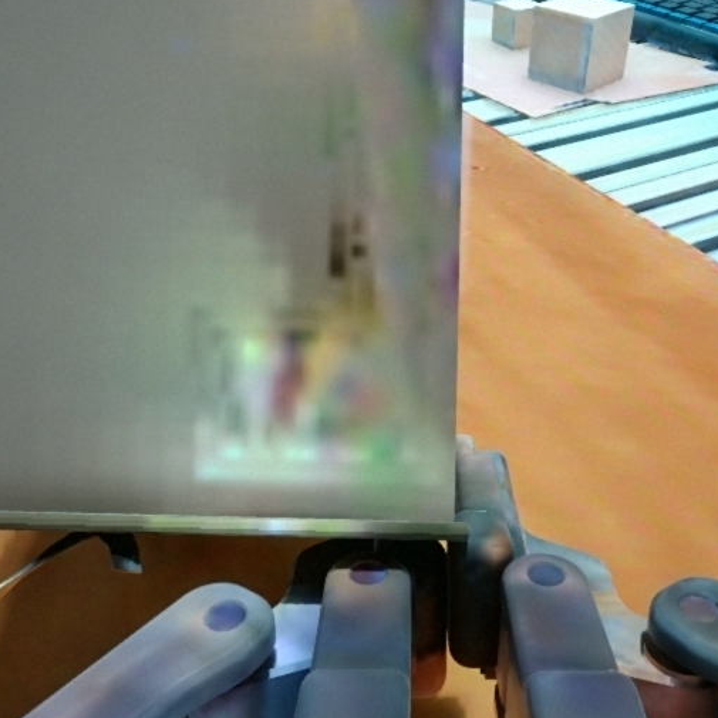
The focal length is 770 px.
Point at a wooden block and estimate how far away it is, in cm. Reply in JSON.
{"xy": [572, 26], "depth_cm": 50.0}
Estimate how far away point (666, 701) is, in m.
0.100
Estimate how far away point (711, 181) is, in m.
0.423
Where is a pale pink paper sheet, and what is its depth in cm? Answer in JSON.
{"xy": [673, 71], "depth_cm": 55.7}
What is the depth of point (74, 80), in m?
0.119
